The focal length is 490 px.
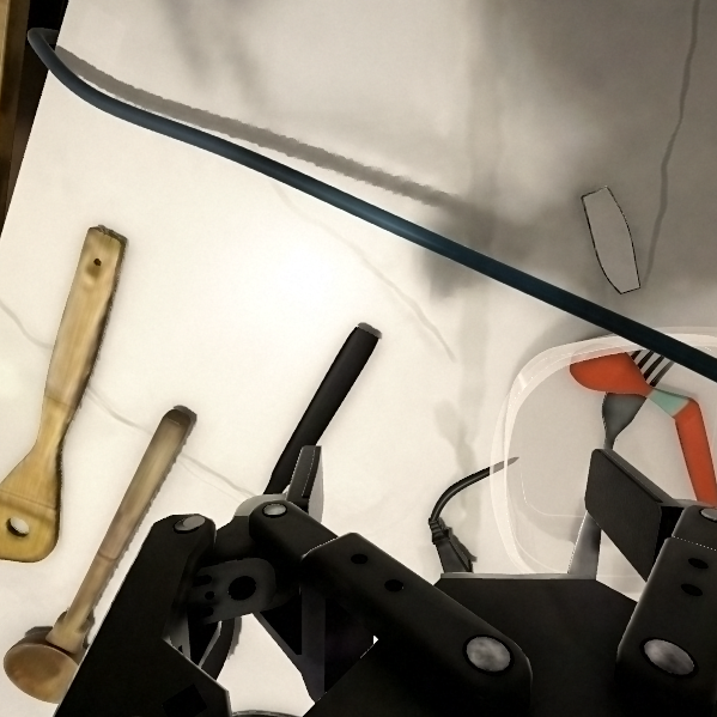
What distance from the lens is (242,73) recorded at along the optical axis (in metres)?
0.264

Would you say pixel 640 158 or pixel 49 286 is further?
pixel 49 286

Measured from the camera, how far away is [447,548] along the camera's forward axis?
13.53 inches

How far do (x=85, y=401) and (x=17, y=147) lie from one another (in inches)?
47.03

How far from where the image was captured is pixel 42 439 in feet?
1.156

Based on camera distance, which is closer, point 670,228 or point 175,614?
point 175,614

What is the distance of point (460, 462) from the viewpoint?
33.1 cm

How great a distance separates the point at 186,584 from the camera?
0.088 m

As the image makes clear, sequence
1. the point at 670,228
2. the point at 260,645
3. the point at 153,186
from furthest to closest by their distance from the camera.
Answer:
the point at 260,645
the point at 153,186
the point at 670,228

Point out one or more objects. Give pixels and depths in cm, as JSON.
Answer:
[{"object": "black slotted spoon", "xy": [278, 481], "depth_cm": 34.3}, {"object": "black power plug", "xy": [460, 560], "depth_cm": 34.3}, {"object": "wooden spatula", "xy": [73, 370], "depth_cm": 33.0}, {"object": "wooden ladle", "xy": [43, 667], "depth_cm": 44.0}, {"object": "red utensil", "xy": [608, 375], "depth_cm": 28.2}]

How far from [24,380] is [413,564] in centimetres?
31.2

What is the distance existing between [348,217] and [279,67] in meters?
0.085

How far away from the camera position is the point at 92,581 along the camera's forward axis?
0.382 m

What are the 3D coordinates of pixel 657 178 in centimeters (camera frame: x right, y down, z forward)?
(16.0, -9.6, 26.0)

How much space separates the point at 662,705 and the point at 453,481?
0.280 metres

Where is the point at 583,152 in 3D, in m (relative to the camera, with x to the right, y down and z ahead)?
(0.120, -0.110, 0.259)

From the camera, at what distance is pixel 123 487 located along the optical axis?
0.369 metres

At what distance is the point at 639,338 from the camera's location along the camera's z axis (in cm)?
19.5
